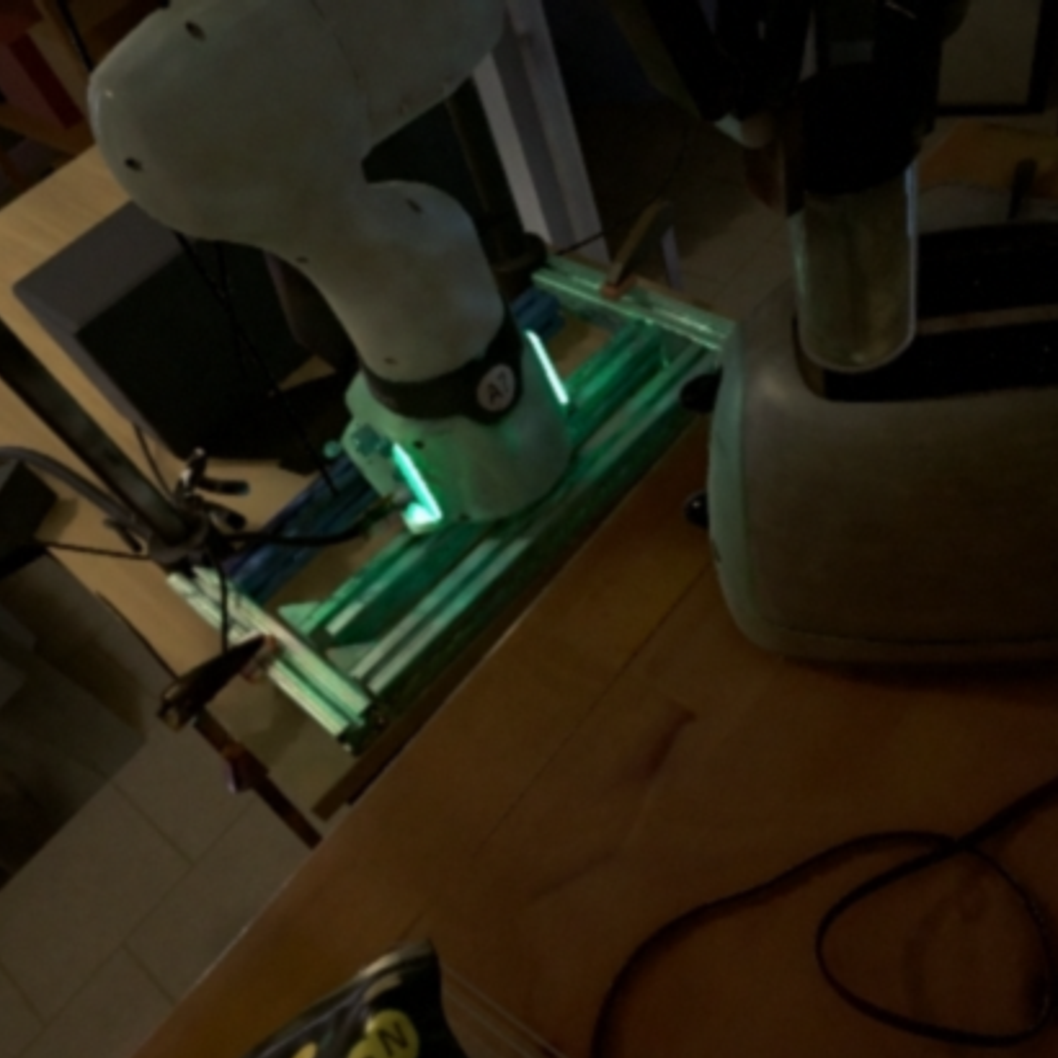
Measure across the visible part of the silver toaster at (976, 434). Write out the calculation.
Actual span ≈ 22.4 cm
Edge pixels: (976, 225), (976, 670)
Span in the image = 670 − 225 = 445 px
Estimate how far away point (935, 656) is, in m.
0.515
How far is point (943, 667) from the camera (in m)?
0.525
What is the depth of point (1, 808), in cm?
169.7
